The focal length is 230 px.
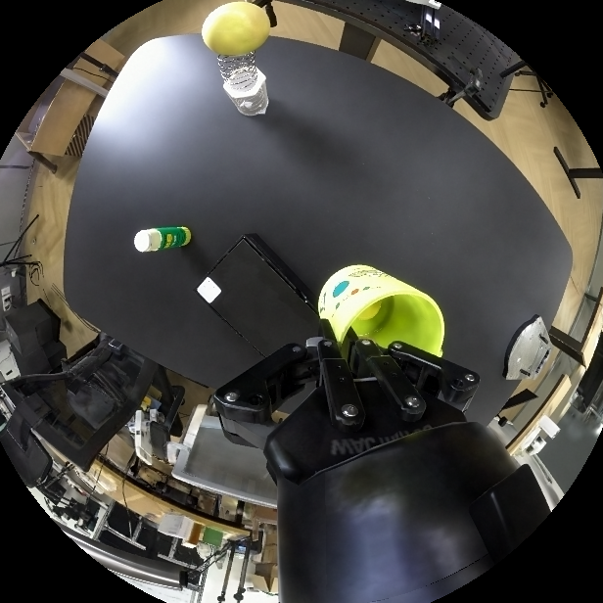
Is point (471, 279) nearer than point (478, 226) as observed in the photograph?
No

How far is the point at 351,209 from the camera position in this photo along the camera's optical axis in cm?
31.2

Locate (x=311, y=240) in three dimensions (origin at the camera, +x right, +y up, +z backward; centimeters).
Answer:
(1.5, 9.0, -32.6)

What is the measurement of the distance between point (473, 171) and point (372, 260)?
0.887 feet

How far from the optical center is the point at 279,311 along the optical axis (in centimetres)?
28.0

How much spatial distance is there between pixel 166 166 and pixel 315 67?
11.84 inches

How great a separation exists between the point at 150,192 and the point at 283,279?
285 millimetres

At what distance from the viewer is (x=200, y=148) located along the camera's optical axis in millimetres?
277

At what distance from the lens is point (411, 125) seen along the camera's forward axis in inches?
10.34

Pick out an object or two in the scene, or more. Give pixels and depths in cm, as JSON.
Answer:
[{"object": "black box", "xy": [286, 277], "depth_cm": 26.8}, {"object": "clear cup", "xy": [248, 97], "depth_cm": 20.4}, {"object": "silver metal plate", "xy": [536, 350], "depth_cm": 38.2}]

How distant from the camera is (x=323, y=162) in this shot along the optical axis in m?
0.290

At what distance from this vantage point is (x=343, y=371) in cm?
9.4

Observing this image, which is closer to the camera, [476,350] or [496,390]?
[476,350]

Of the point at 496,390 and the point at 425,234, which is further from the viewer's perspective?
the point at 496,390

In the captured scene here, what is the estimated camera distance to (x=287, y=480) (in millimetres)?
50

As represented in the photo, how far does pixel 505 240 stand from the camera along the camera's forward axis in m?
0.316

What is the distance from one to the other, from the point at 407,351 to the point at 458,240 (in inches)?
12.84

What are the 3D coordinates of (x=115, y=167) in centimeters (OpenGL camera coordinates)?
(-35.2, 25.3, -27.3)
